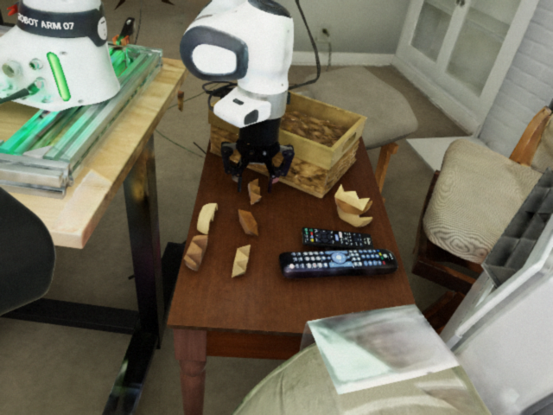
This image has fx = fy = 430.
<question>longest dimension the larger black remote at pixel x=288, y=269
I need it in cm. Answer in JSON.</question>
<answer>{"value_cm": 20.6}</answer>
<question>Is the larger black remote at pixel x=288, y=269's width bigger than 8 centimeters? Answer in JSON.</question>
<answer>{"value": false}</answer>
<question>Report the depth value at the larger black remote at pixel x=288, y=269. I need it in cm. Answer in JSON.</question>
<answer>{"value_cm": 70.9}</answer>
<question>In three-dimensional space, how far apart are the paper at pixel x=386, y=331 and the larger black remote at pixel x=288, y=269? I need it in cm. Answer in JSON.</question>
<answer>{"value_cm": 23.1}</answer>
